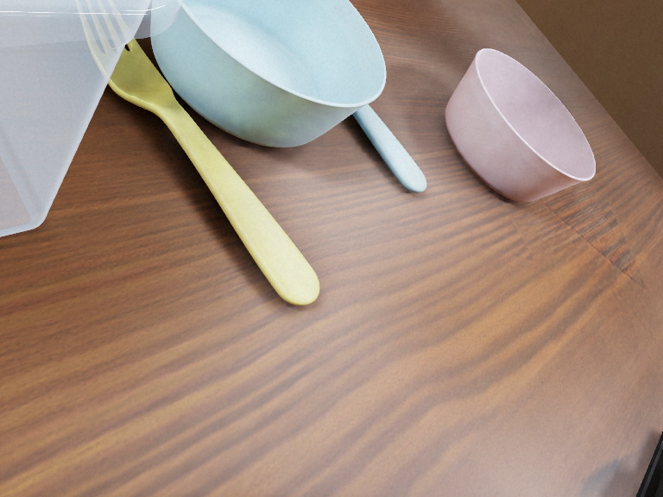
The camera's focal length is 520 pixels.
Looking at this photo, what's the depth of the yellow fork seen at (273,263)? roughly 0.209 m
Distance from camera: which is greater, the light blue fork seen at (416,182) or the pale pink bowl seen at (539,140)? the pale pink bowl
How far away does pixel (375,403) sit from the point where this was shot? roughly 0.213 m
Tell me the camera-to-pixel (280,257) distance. roughly 0.213 m
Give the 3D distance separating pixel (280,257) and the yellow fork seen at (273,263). roughly 0.005 m
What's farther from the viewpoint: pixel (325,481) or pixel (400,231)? pixel (400,231)
